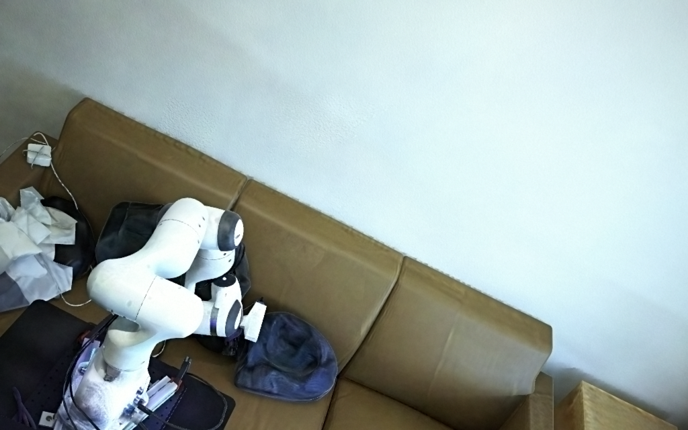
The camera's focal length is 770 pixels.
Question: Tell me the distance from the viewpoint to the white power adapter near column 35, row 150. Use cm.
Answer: ~246cm

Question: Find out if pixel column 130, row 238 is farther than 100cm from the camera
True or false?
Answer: true

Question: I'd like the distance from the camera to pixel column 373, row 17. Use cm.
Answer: ~217cm

